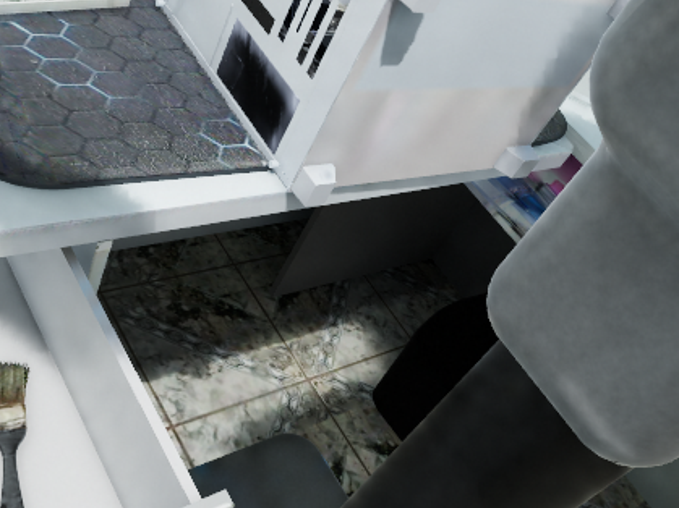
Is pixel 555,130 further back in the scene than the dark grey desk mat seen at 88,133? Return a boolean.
True

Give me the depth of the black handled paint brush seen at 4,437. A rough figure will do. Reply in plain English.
Seen from the camera, the black handled paint brush seen at 4,437 lies at a depth of 67 cm.

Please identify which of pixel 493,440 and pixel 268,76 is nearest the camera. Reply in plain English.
Of pixel 493,440 and pixel 268,76, the shallower in depth is pixel 493,440.

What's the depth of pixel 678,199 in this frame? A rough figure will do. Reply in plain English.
Along the camera's viewing axis, pixel 678,199 is 35 cm out.

